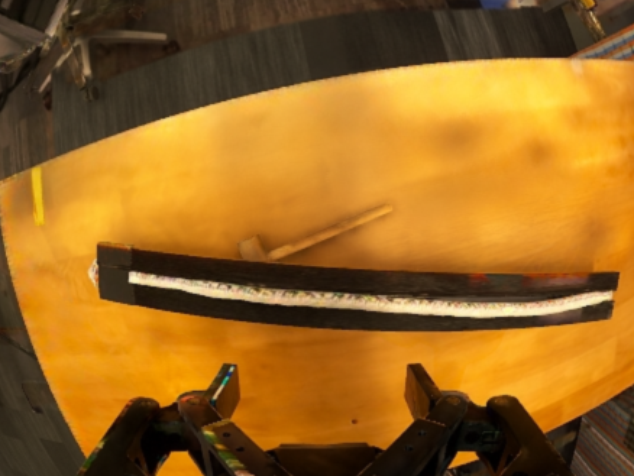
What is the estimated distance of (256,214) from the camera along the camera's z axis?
0.391 m

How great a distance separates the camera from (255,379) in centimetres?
42.1

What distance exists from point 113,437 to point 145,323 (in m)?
0.372

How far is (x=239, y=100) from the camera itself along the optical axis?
37.3 cm

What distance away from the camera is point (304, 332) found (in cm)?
41.0

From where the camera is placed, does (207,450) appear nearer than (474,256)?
Yes

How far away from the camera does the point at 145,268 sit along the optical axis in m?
0.345

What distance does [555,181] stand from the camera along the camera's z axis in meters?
0.378

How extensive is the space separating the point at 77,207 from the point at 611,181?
2.558 ft

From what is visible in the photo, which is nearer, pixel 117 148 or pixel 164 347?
pixel 117 148

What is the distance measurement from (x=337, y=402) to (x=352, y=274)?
0.670 ft

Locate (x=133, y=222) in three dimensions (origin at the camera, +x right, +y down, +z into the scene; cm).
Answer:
(-23.5, -1.8, 39.6)

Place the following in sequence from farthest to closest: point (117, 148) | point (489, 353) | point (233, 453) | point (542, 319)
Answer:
point (489, 353)
point (117, 148)
point (542, 319)
point (233, 453)

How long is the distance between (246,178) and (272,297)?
142 millimetres

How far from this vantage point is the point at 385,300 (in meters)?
0.334

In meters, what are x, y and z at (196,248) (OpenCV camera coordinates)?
(-0.147, 0.013, 0.398)

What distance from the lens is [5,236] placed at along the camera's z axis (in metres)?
0.405
